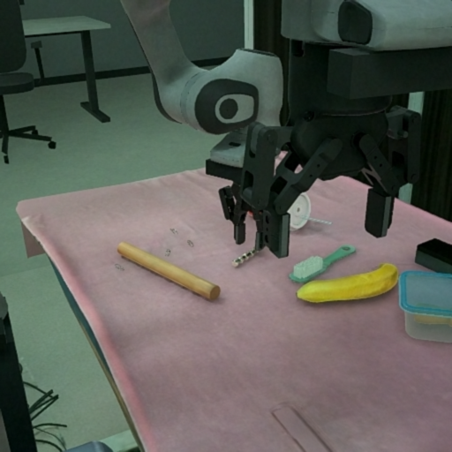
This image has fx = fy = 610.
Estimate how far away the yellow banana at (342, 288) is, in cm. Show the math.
Actual span ≈ 16.7 cm
Edges: (301, 299), (398, 274)
Span in the image = √((398 - 301)² + (299 - 274)²) = 100 px
Distance = focal length · actual span / span in the image = 610 · 16.7 / 100 = 101.9 cm
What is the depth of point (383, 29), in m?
0.339
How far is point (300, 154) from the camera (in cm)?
43.9
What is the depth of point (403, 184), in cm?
49.1
